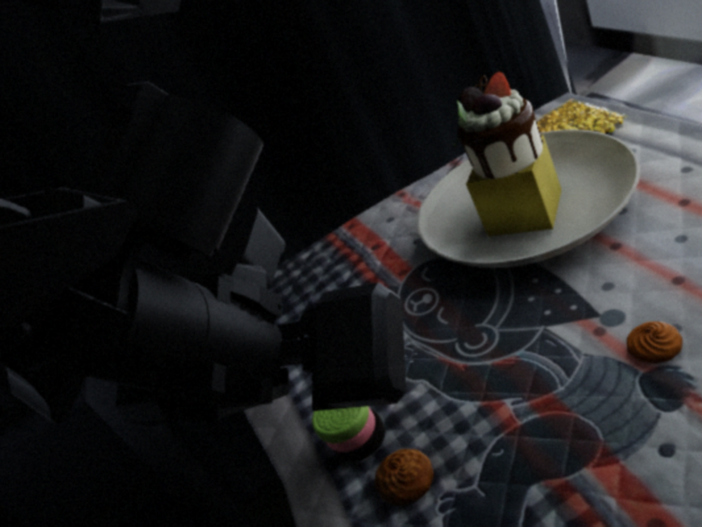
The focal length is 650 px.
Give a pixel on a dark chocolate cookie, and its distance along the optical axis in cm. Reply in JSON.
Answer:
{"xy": [374, 442], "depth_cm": 45.1}

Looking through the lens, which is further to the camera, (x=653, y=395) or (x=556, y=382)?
(x=556, y=382)

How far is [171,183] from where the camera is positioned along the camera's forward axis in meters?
0.275

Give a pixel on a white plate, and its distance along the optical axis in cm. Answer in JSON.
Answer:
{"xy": [593, 173], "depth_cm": 59.0}

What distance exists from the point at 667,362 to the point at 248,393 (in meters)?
0.265

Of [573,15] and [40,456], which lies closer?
[40,456]

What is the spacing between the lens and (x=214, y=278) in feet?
1.072

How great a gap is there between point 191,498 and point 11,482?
0.214 metres

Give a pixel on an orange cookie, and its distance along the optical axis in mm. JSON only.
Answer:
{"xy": [665, 336], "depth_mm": 417}

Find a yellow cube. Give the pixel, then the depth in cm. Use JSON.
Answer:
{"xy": [534, 194], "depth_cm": 54.0}

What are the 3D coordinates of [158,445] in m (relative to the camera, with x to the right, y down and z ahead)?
(-0.240, 0.228, 0.802)

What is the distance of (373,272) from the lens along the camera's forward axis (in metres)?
0.628

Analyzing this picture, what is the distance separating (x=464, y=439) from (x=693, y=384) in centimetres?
14.4

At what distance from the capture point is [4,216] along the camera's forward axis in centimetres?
22.7

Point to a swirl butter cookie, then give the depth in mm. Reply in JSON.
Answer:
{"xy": [408, 468], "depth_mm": 417}

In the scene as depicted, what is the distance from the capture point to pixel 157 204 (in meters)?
0.273

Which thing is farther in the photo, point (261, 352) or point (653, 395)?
point (653, 395)

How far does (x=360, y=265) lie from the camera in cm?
64.6

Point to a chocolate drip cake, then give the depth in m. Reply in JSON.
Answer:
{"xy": [505, 124], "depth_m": 0.513}

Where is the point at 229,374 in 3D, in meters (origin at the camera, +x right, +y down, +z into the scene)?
(-0.061, 0.056, 0.323)

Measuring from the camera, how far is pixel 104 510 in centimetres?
72.9

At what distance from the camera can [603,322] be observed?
46.1cm

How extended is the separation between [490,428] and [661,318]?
0.140 metres
